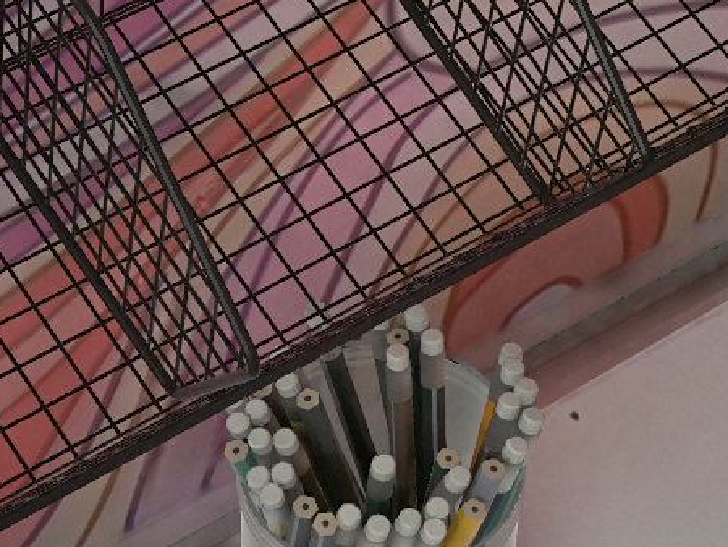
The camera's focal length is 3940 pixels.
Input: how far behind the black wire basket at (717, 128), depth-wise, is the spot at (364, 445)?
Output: 17.9 centimetres.
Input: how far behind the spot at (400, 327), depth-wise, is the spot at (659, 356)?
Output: 20.7 centimetres.
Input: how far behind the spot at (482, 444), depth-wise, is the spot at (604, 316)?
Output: 29.6 centimetres.
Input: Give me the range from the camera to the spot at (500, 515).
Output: 112.5 centimetres.
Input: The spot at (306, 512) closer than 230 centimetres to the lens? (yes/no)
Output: Yes.
